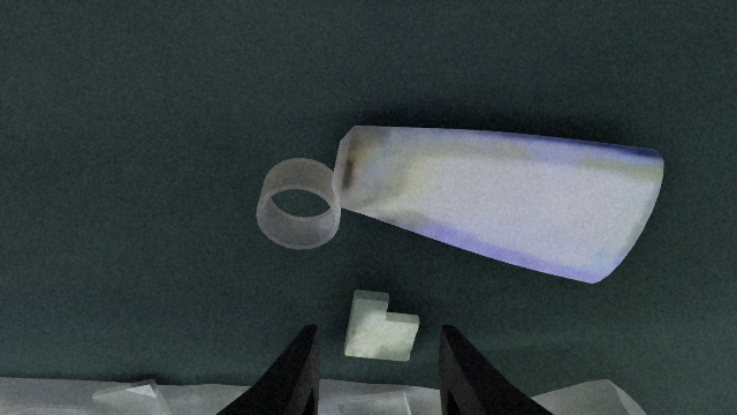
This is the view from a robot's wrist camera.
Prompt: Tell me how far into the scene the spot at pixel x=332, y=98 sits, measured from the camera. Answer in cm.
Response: 9.8 centimetres

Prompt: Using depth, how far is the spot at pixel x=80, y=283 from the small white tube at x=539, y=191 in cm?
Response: 10.6 centimetres

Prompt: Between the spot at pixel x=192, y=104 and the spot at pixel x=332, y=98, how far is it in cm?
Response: 2.6 centimetres

